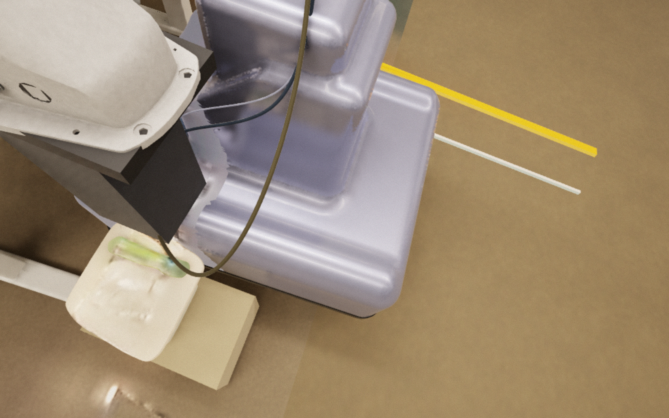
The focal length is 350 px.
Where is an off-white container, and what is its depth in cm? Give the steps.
Position in the image: (113, 281)
Endpoints: (88, 264), (179, 319)
Span in the image = sqrt((179 - 88)^2 + (319 - 264)^2) = 106 px
True span ≈ 21.0 cm
Depth = focal length * true span / span in the image = 350 * 21.0 / 106 = 69.3 cm
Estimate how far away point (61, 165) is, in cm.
42.8
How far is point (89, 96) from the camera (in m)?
0.286
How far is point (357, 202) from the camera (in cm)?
76.0
